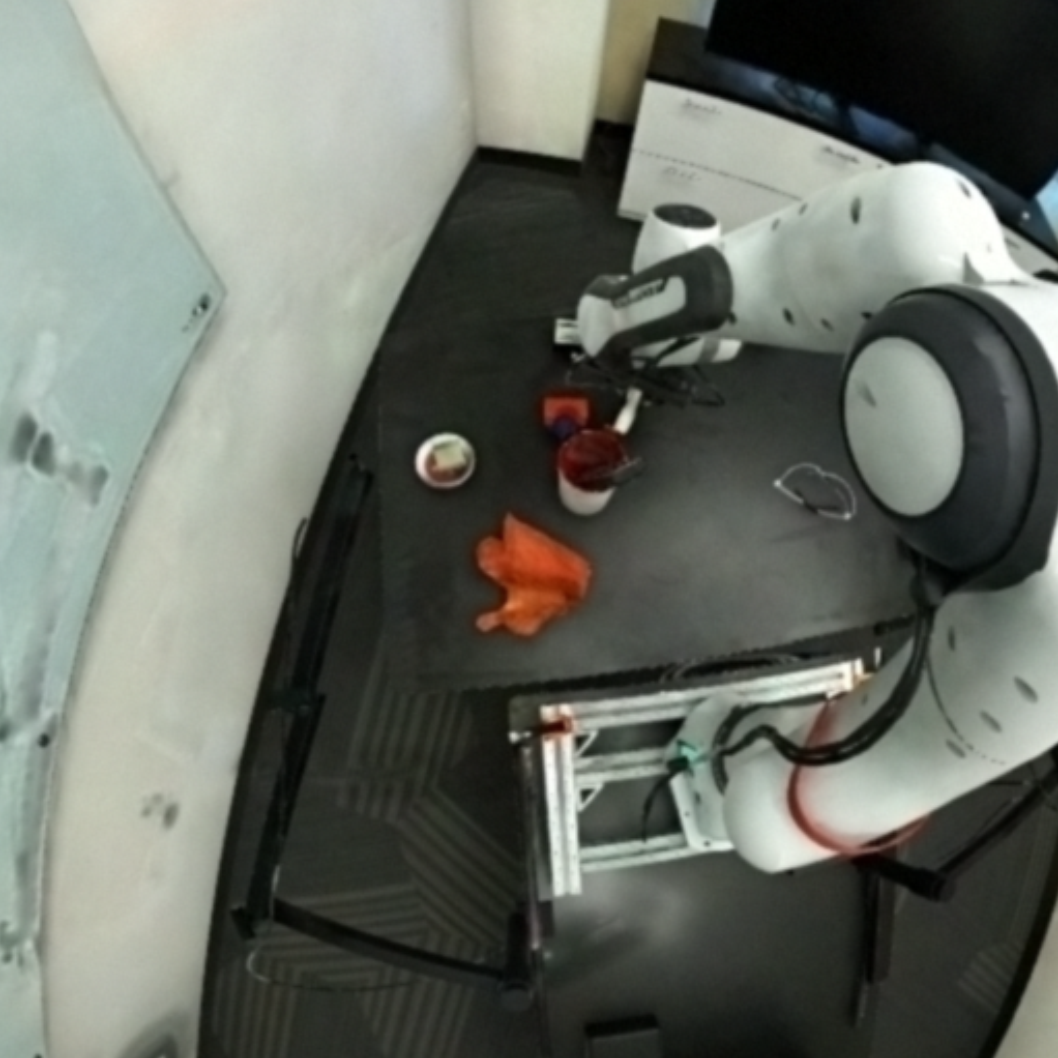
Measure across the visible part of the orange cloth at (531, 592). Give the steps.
Real span ≈ 13.6 cm
Edge pixels: (478, 561), (565, 612)
Span in pixels = sqrt((565 - 478)^2 + (612 - 561)^2) = 101 px
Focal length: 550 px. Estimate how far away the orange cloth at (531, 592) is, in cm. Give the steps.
Depth = focal length * real span / span in pixels = 550 * 13.6 / 101 = 74.1 cm
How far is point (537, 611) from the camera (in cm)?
73.7
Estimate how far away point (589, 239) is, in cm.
201.3
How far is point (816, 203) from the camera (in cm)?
24.7
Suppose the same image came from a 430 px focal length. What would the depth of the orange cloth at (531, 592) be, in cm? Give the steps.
Depth = focal length * real span / span in pixels = 430 * 13.6 / 101 = 57.9 cm
